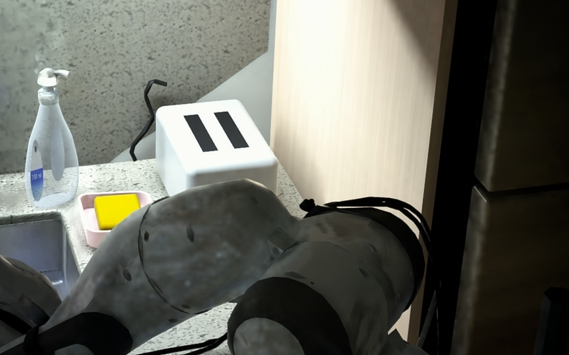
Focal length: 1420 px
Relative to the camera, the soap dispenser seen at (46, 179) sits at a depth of 247 centimetres.
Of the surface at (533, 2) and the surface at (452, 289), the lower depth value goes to the surface at (533, 2).
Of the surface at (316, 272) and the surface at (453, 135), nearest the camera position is the surface at (316, 272).
